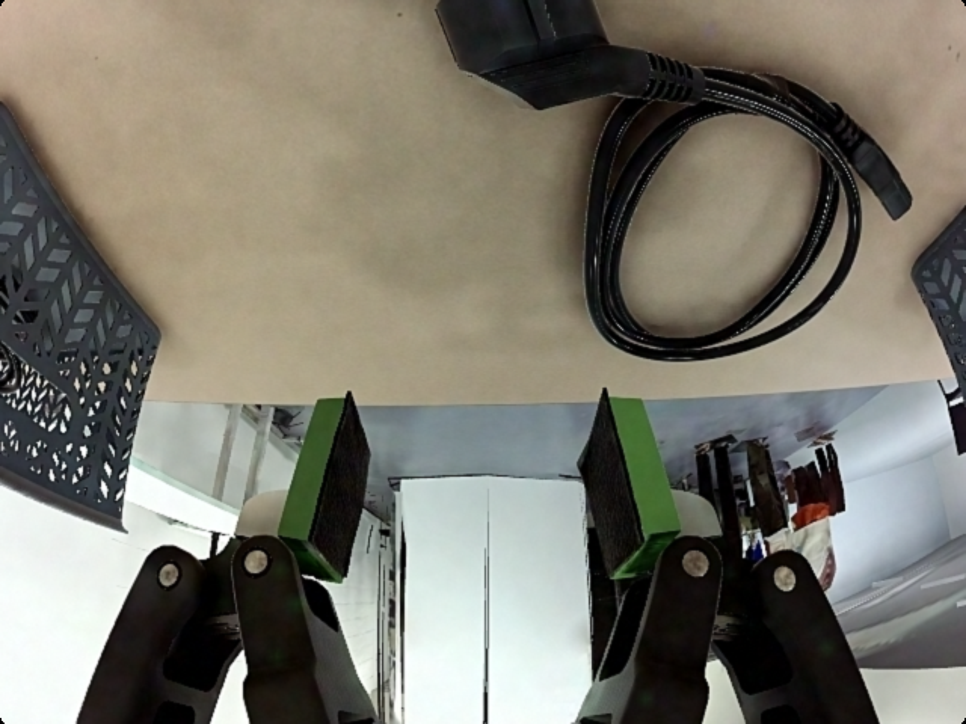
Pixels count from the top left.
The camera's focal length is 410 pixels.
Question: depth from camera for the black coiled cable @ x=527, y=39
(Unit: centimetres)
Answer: around 6.7 centimeters

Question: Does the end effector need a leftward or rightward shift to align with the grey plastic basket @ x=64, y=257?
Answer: left

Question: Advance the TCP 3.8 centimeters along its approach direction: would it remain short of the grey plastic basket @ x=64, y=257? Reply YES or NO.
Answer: YES

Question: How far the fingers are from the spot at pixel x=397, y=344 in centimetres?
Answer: around 14.3 centimeters

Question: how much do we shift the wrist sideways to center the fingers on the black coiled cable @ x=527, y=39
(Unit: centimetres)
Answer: 1.1 centimeters right

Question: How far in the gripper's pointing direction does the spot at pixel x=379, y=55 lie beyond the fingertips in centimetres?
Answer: around 6.5 centimeters

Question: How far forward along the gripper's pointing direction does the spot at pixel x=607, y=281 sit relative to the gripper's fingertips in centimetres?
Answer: around 8.3 centimeters

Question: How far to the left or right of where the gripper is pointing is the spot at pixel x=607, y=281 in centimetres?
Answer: 5.6 centimeters right

